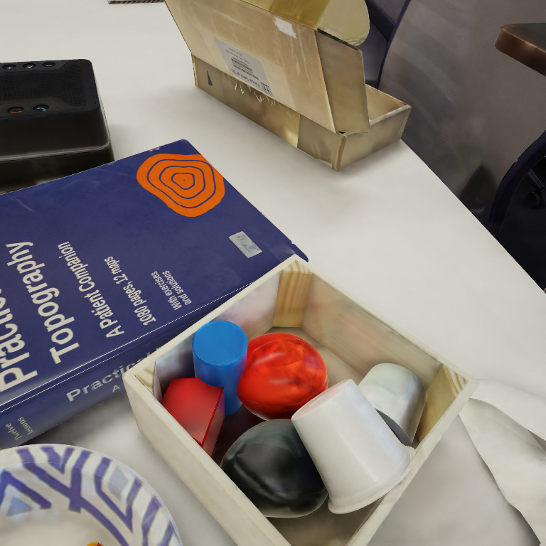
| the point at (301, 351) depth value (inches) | 10 |
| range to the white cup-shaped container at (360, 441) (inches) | 8 |
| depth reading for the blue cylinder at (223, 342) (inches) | 9 |
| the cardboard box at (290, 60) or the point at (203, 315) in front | point at (203, 315) |
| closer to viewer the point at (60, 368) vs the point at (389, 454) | point at (389, 454) |
